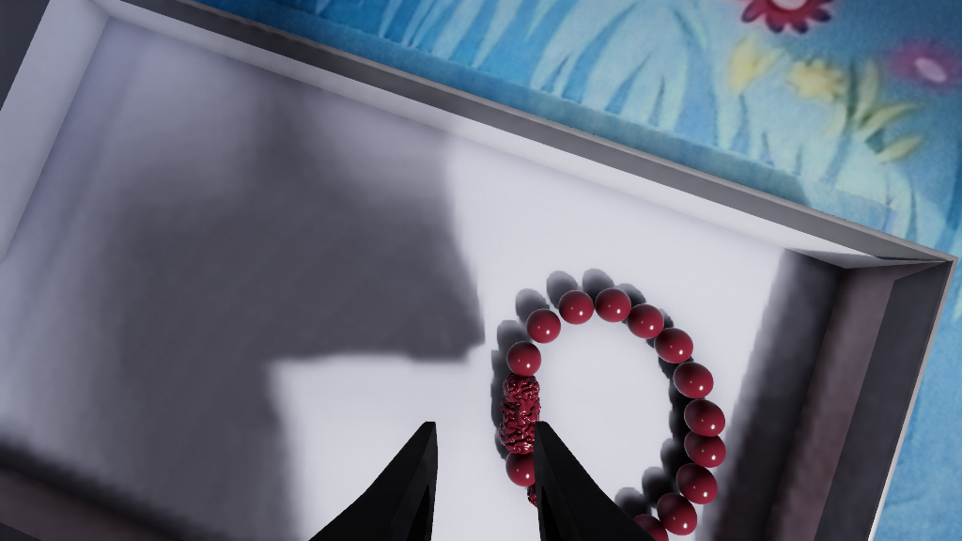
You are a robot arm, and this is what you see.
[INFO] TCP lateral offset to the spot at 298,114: left: 3 inches
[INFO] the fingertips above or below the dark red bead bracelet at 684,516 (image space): above
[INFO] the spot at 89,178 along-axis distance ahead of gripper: 3 inches
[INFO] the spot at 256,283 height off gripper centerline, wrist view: up: 1 inch
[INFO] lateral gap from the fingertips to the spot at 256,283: left: 3 inches
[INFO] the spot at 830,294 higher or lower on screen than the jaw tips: higher
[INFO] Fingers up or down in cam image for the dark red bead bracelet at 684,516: down
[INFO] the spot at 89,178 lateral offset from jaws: left: 6 inches
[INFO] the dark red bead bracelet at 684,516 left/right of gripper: right
